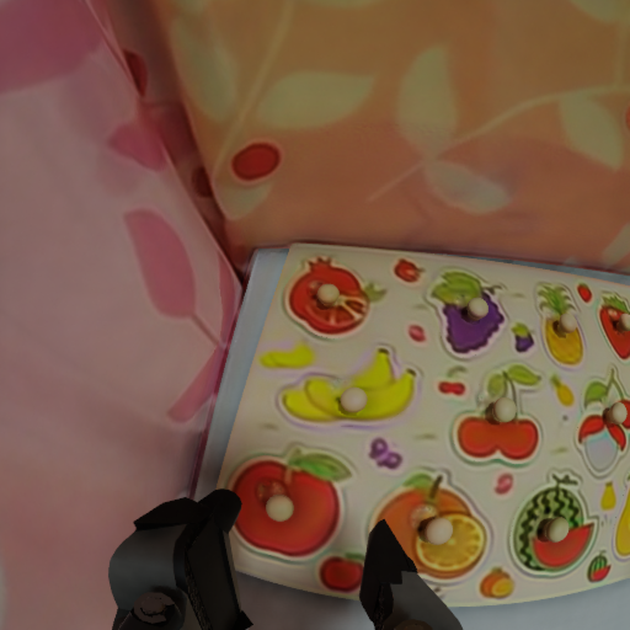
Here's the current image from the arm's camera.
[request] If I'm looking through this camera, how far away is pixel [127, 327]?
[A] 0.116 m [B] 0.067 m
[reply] A
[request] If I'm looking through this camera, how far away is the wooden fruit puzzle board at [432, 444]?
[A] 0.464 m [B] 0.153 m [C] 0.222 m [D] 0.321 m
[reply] B
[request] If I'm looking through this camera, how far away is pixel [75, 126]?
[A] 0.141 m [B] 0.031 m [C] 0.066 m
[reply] C
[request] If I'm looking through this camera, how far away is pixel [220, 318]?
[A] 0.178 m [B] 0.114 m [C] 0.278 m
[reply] A
